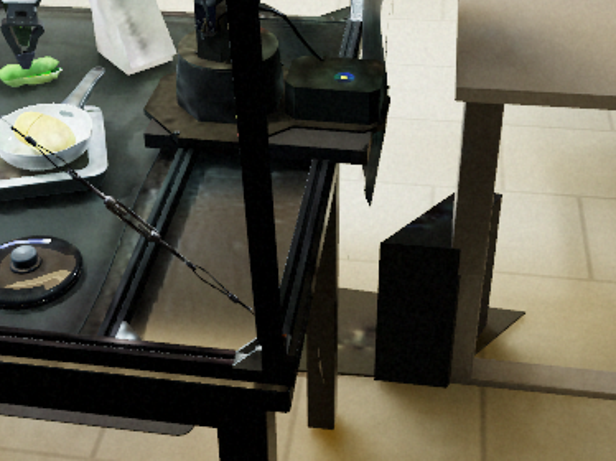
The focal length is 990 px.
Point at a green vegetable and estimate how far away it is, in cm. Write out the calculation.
Location: (12, 76)
Endpoints: (1, 79), (56, 67)
Size in the image = √((56 - 1)² + (79 - 67)²) = 56 px
Real size ≈ 7.6 cm
Distance = focal length · real size / size in the image = 990 · 7.6 / 56 = 134.4 cm
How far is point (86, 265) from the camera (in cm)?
104.8
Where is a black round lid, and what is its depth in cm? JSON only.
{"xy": [45, 279], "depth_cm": 101.1}
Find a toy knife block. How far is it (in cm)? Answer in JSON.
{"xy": [140, 32], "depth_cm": 137.9}
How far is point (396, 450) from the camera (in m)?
1.781
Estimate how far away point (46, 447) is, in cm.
181.9
